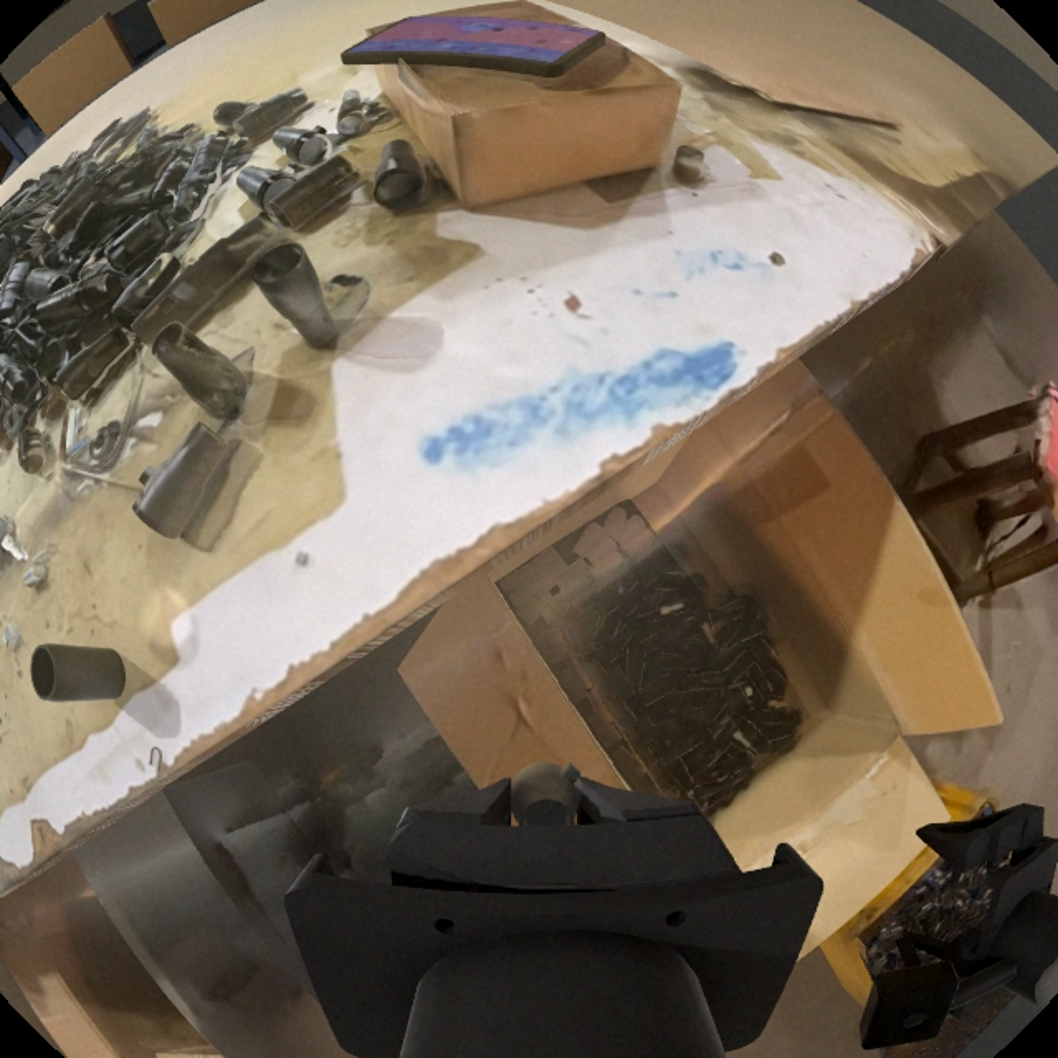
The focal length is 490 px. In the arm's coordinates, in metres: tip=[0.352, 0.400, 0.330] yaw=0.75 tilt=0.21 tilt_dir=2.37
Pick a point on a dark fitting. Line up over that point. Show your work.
Dark fitting: pixel (324, 190)
Going straight down, the gripper lands at: (538, 707)
Gap right in the picture ≈ -0.114 m
Gap up in the picture ≈ 0.281 m
Picture right, in the arm's axes = (cos(yaw), sin(yaw)) = (cos(0.75), sin(0.75)) = (0.732, 0.682)
Picture up, in the arm's axes = (-sin(yaw), cos(yaw)) = (-0.682, 0.732)
Move = gap right × picture right + gap up × picture up = -0.114 × (0.732, 0.682) + 0.281 × (-0.682, 0.732) = (-0.275, 0.128) m
Goal = tip + move = (0.352, 0.400) + (-0.275, 0.128) = (0.077, 0.528) m
Distance to move = √((-0.275)² + 0.128²) = 0.303 m
Lined up before moving (within 0.02 m)? 0.303 ≥ 0.02, so no
